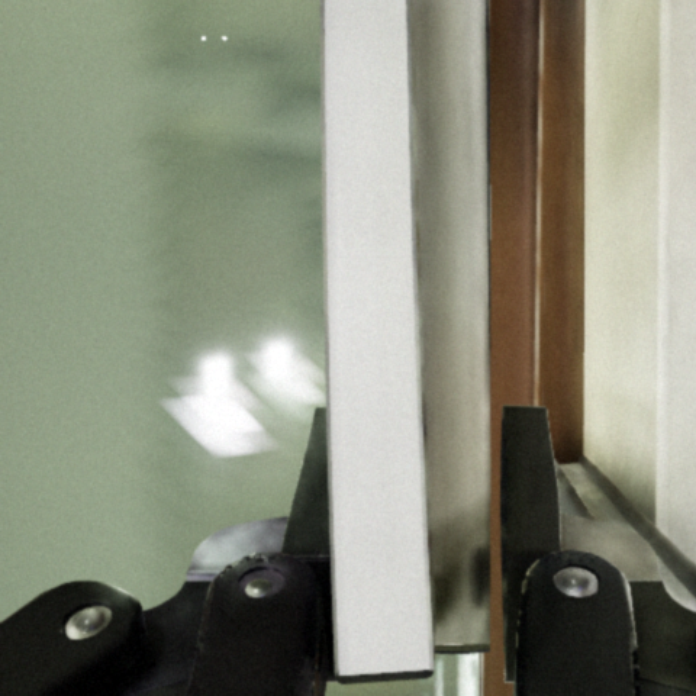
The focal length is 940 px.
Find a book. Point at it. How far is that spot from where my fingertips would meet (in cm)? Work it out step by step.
Where the fingertips would meet: pixel (432, 455), depth: about 15.1 cm
Book: pixel (396, 580), depth: about 9.8 cm
Forward = object depth - fingertip depth = 9.8 - 15.1 = -5.3 cm
Right of the fingertips: about -0.2 cm
Down from the fingertips: about 0.7 cm
Distance = sqrt(forward^2 + right^2 + down^2) = sqrt((-5.3)^2 + (-0.2)^2 + 0.7^2) = 5.3 cm
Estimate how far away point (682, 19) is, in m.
0.253
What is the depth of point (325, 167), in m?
0.104
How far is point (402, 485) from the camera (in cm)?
9.9
